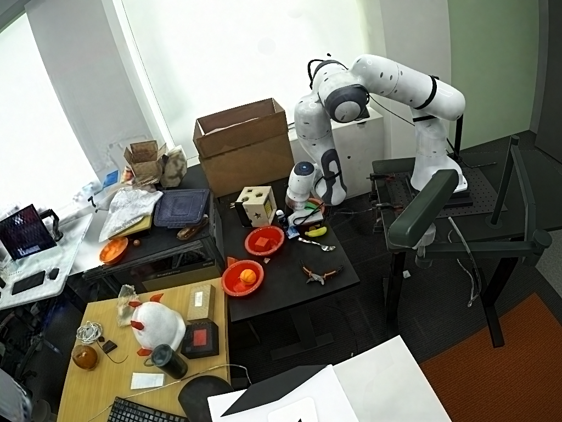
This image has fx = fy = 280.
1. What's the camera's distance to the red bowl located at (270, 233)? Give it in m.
1.27 metres.
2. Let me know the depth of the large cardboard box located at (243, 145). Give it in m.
1.48 metres.
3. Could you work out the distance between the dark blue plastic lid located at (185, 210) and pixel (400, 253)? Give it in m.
1.03 metres.
